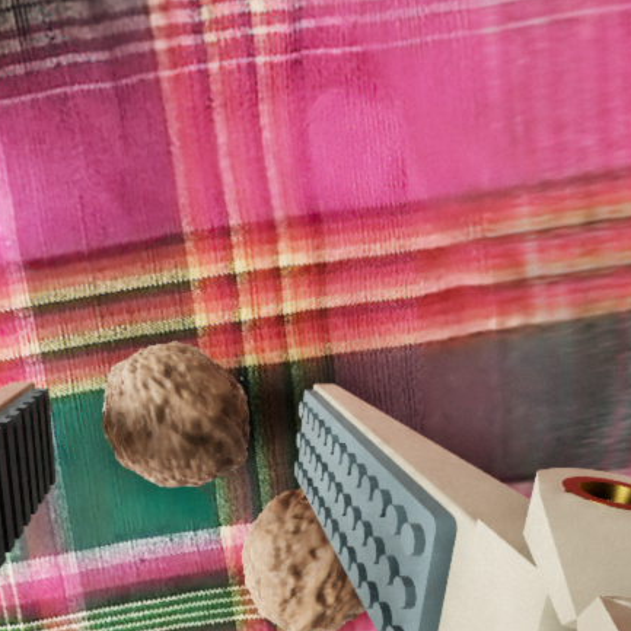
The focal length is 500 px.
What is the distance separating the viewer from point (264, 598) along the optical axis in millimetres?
94

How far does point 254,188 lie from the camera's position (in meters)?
0.12

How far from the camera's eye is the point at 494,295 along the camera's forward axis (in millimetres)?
136

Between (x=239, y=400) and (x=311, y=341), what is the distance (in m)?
0.03

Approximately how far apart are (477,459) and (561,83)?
0.280 ft

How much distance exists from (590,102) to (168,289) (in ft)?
0.34

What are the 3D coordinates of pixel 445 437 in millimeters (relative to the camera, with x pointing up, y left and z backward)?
(-32, -29, -130)

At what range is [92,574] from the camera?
0.341 feet

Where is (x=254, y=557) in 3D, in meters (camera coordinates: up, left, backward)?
(-0.050, 0.013, -0.095)

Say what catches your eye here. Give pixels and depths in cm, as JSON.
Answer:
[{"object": "brown walnut", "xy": [152, 433], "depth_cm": 8.6}]

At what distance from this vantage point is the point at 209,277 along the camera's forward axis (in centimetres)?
11.9

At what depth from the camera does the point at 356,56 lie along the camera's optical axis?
13.3 centimetres

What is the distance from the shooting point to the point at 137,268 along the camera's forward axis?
0.378ft

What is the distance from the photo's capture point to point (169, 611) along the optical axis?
10.8 centimetres
